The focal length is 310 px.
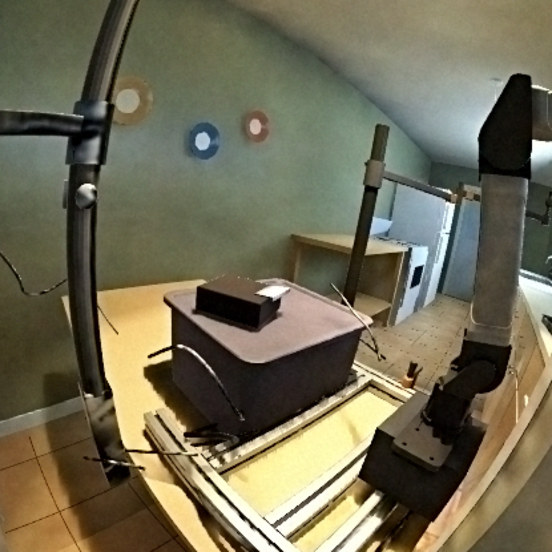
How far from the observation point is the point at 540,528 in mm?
65

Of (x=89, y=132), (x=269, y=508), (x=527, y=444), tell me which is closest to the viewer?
(x=527, y=444)

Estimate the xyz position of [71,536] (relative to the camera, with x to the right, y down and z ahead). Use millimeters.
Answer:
(-819, 958, 714)

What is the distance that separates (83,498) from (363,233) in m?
1.49

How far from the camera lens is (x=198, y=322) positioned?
0.50 meters

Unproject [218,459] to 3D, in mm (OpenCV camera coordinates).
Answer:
(-90, 271, 406)

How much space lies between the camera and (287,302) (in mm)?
673

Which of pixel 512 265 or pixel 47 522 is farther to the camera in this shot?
pixel 47 522

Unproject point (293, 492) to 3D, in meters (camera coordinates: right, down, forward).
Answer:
(0.021, 0.333, 0.401)

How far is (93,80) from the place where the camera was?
25.5 centimetres

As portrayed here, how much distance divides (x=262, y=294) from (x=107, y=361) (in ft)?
1.44

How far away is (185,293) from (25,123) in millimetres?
466

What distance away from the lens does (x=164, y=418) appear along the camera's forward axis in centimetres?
47.2

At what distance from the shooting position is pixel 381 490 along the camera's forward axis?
36.5cm

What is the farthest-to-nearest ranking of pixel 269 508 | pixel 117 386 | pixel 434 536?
1. pixel 434 536
2. pixel 117 386
3. pixel 269 508

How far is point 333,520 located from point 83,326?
1.416 feet

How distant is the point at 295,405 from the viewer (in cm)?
53.7

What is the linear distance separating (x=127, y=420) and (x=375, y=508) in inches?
17.74

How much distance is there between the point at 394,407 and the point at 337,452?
224 mm

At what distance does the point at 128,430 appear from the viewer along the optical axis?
1.549 ft

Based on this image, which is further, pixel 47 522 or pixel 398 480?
pixel 47 522

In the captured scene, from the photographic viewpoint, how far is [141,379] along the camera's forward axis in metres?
0.62

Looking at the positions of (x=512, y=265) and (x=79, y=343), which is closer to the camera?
(x=512, y=265)
